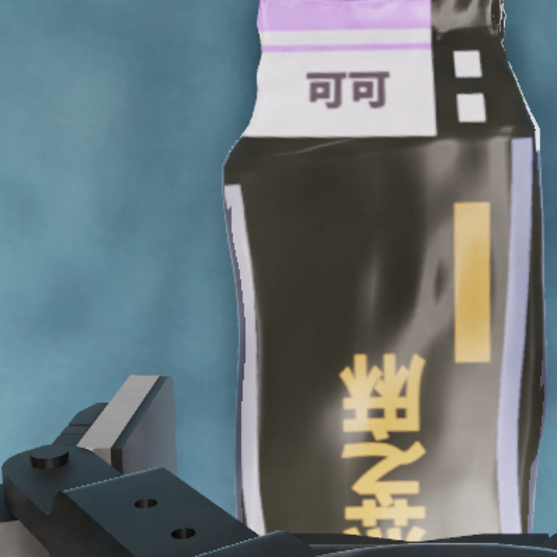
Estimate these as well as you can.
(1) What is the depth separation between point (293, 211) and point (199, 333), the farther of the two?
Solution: 0.045 meters
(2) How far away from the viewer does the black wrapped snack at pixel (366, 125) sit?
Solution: 0.168 meters
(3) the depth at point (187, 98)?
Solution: 0.206 meters
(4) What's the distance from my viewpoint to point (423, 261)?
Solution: 0.169 meters
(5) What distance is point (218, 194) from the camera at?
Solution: 0.210 meters
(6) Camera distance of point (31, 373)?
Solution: 0.220 meters
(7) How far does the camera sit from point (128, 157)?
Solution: 0.210 meters
